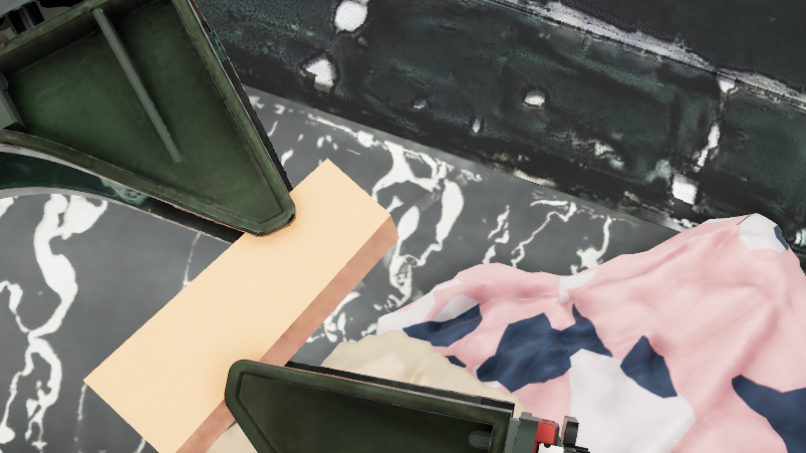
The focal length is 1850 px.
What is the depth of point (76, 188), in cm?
59.0
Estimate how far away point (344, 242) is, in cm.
51.6
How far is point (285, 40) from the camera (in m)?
0.828
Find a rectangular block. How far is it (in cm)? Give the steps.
Location: (222, 305)
Edge pixels: (133, 427), (366, 193)
Span in pixels = sqrt((366 - 133)**2 + (427 - 193)**2) = 330 px
Real span ~ 9.2 cm
Depth = focal length * real span / span in pixels = 1850 * 9.2 / 330 = 51.6 cm
